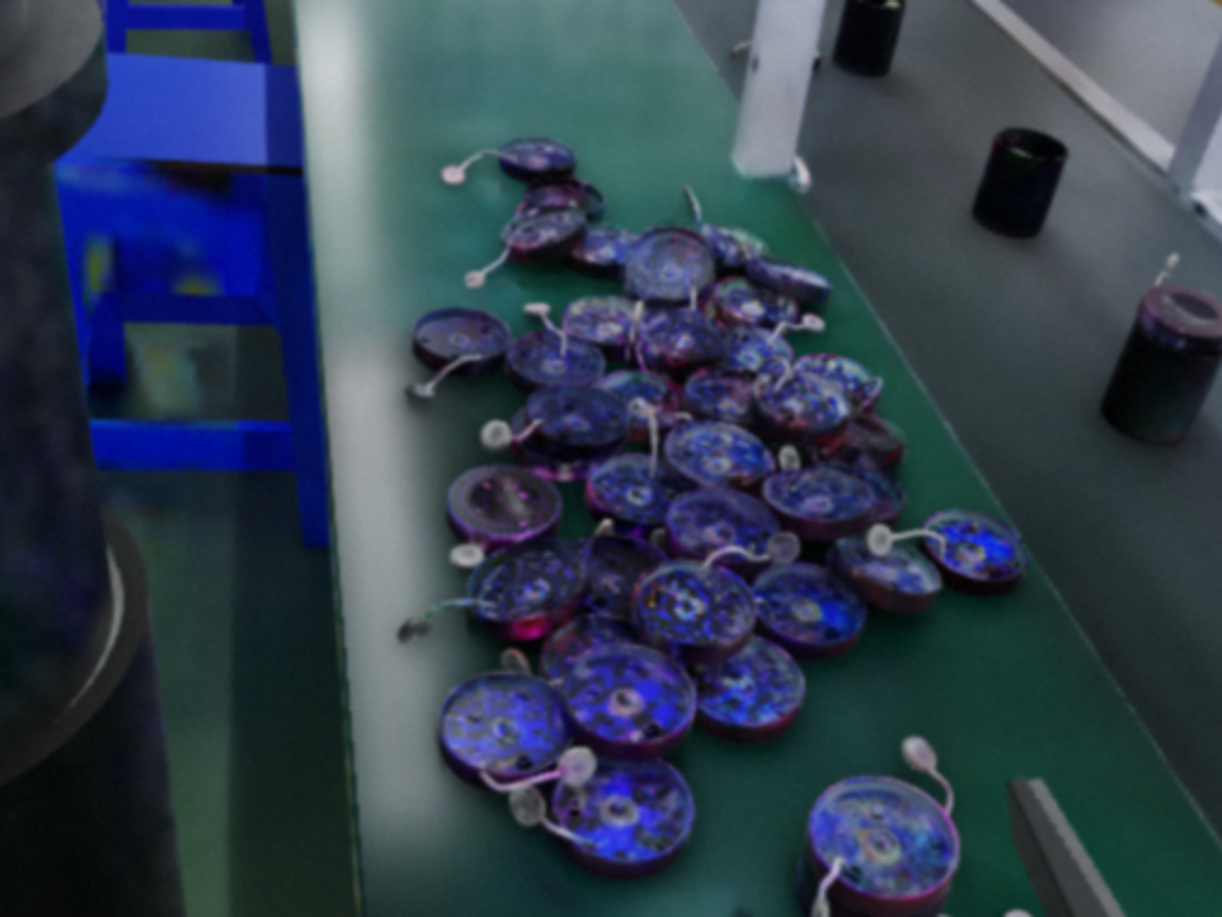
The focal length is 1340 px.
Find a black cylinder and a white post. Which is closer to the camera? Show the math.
Black cylinder: at (1162, 391), depth ≈ 86.9 cm
White post: at (774, 127), depth ≈ 108.5 cm
Compare the depths: 86.9 < 108.5
Closer: black cylinder
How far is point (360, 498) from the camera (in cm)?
71.6
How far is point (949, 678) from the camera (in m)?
0.678
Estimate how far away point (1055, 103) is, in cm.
138.4
